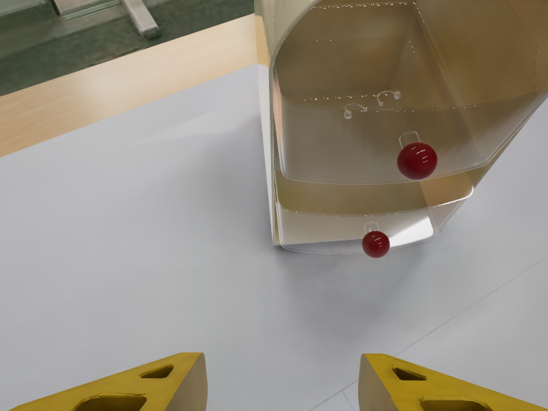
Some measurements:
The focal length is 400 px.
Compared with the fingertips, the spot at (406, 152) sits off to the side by 5 cm right.
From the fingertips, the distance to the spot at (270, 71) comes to 11 cm.
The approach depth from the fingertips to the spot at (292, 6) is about 8 cm.
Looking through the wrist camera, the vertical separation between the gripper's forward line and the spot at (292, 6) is 8 cm up.
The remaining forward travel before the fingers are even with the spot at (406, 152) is 10 cm.
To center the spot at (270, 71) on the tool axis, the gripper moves 1 cm left and 6 cm up.
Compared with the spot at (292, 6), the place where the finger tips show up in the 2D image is lower.
